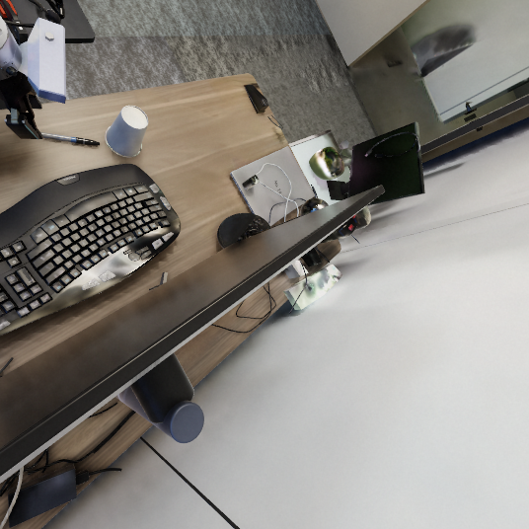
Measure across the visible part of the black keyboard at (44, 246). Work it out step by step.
Physical size ≈ 23.6 cm
Endpoints: (21, 199), (74, 304)
Apparent size = √((74 - 21)² + (304 - 199)²) = 118 px
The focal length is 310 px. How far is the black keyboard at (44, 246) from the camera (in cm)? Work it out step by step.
Distance from the camera = focal length · physical size / apparent size = 310 · 23.6 / 118 = 62.0 cm
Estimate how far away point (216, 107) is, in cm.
98.2
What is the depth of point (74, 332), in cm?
62.8
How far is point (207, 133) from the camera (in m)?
0.938
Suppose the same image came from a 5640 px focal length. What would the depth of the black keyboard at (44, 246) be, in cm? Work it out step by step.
Distance from the camera = focal length · physical size / apparent size = 5640 · 23.6 / 118 = 1128.0 cm
